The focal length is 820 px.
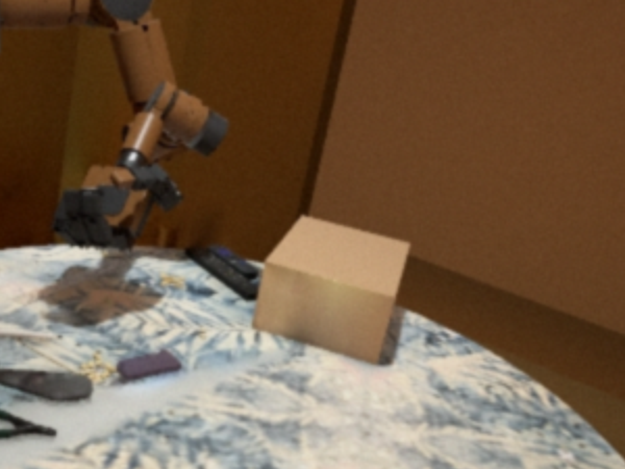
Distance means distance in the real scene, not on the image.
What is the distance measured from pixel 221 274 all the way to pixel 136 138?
323 millimetres

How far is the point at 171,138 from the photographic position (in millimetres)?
1495

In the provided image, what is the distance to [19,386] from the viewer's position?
103.9 centimetres

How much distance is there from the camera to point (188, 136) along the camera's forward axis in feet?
4.757

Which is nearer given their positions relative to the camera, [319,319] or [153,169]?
[153,169]

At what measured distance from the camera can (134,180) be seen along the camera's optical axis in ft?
3.970

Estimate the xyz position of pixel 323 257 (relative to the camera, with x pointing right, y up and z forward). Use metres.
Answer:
(0.017, -0.039, 1.430)

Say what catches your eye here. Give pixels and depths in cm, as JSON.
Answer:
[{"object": "dark grey elongated slab", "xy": [28, 380], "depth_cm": 104.6}, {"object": "long black remote control", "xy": [244, 290], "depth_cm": 149.4}]

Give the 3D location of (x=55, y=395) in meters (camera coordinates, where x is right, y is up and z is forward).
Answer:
(-0.334, -0.209, 1.037)

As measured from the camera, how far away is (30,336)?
1.169m

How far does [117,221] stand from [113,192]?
0.199 feet

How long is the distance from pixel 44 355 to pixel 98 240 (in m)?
0.189

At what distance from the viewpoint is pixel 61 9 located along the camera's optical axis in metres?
1.567

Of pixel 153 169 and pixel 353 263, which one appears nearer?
pixel 153 169

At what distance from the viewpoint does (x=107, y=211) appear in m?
1.290

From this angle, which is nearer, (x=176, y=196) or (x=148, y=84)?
(x=176, y=196)

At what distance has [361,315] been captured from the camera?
4.412 ft

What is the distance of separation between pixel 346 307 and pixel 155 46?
0.676 m
